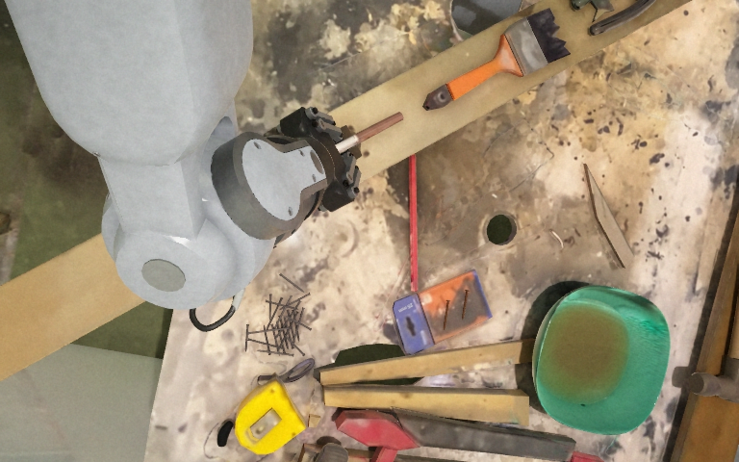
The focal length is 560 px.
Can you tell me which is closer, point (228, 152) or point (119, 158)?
point (119, 158)

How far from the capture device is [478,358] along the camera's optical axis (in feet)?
2.223

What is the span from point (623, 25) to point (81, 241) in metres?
1.093

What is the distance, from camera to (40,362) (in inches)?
42.15

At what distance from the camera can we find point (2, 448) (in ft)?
2.479

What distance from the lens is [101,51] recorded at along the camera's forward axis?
211 millimetres

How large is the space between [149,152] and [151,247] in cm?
5.7

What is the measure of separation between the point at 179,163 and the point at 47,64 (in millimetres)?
62

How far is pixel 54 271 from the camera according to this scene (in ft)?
1.872

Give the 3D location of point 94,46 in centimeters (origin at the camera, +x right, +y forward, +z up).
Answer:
(-10.2, 21.0, 6.9)

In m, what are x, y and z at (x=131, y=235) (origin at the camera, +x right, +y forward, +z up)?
(-0.117, 0.276, -0.002)

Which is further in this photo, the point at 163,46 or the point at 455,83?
the point at 455,83

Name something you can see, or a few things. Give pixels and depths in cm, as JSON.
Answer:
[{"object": "wood wedge", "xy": [610, 232], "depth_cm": 71.0}, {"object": "red hacksaw", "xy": [522, 442], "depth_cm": 67.0}, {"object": "wood offcut", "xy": [479, 398], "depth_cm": 66.6}, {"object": "yellow tape measure", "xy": [267, 432], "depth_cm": 61.0}, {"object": "green bowl", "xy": [615, 384], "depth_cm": 70.6}, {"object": "orange paintbrush", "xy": [528, 49], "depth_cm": 63.4}]

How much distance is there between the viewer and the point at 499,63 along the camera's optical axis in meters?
0.631

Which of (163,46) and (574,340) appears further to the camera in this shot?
(574,340)

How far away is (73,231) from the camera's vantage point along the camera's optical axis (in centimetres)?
119.7

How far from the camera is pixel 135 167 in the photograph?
0.814ft

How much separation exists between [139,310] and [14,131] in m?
0.449
